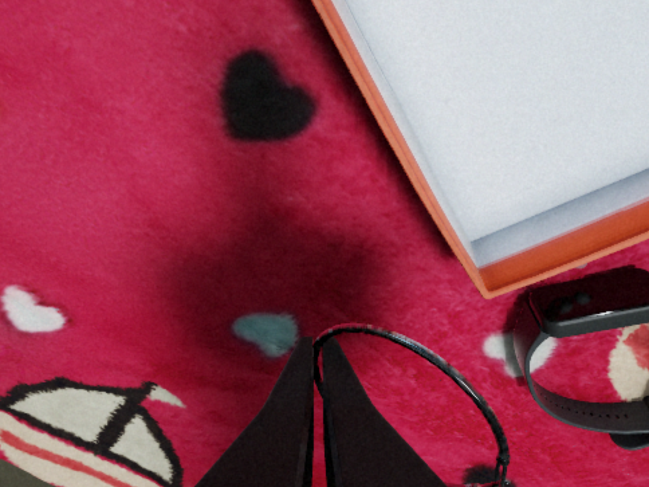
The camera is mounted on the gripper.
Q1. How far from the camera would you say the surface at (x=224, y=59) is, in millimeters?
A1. Somewhere near 136 mm.

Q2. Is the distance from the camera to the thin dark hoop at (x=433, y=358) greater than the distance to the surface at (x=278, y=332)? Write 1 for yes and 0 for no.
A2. 0

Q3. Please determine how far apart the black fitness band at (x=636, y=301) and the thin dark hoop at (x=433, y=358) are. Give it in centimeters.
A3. My estimate is 11.4 cm.

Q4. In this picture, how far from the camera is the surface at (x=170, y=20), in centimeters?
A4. It's 13.2 cm away.

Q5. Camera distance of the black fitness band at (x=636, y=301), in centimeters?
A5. 14.7 cm, roughly.

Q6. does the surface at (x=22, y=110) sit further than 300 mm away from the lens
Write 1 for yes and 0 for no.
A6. 0

